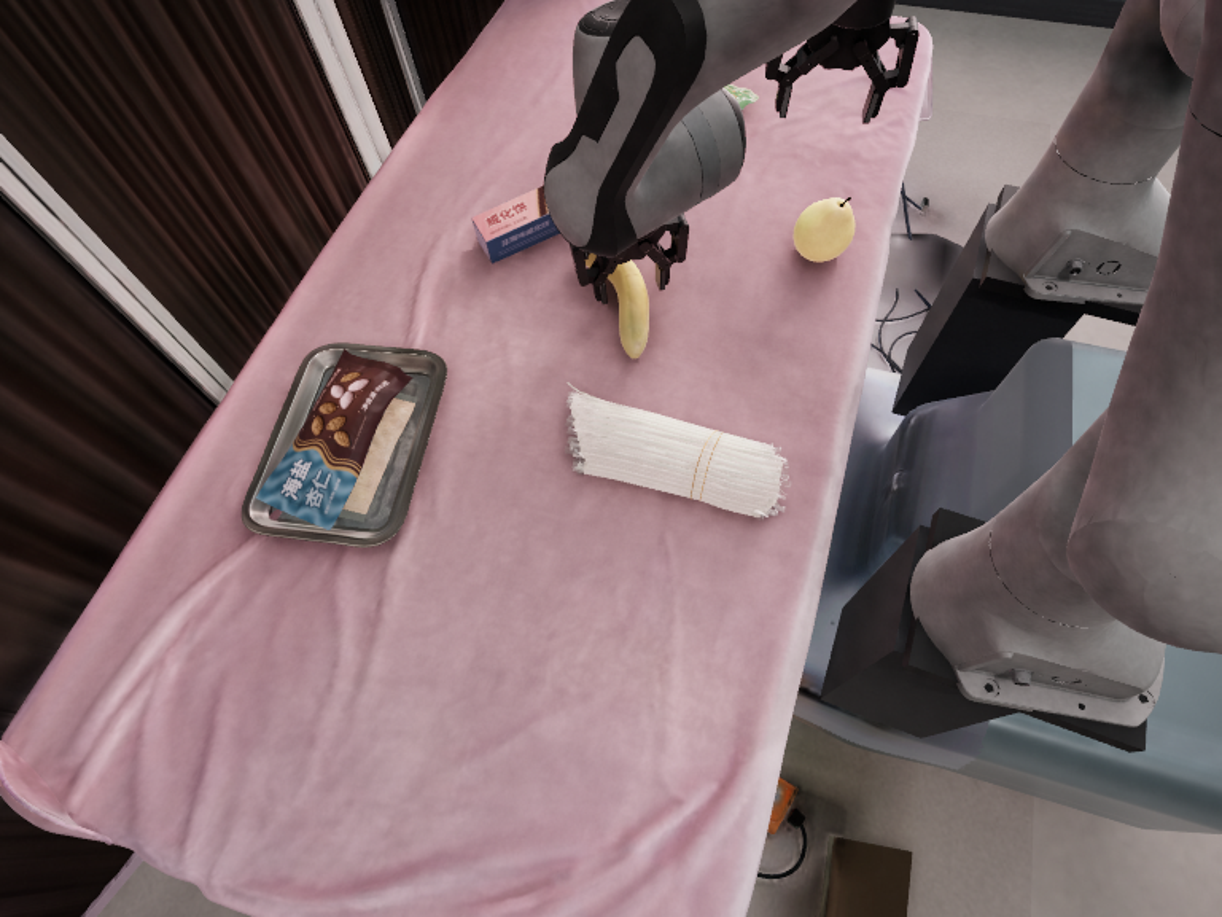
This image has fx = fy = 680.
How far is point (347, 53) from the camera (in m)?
0.99
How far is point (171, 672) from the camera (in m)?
0.69
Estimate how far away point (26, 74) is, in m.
0.59
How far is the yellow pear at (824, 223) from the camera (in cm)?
81.4
